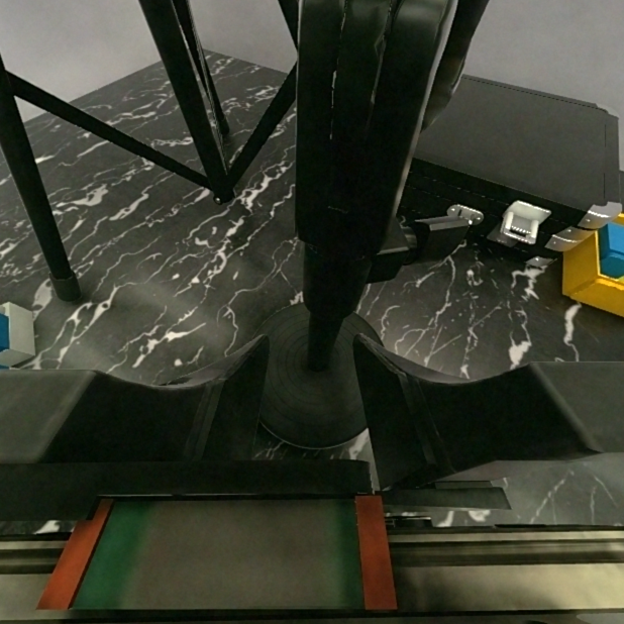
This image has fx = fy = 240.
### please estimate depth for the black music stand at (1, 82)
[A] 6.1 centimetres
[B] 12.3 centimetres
B

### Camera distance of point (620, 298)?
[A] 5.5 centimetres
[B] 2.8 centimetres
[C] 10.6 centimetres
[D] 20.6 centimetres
D

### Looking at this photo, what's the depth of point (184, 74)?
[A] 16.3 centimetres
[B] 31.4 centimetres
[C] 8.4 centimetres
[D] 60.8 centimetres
A

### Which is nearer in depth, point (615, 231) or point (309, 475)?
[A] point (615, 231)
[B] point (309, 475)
B

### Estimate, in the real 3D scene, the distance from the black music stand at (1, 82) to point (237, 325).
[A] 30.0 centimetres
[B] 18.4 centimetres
B

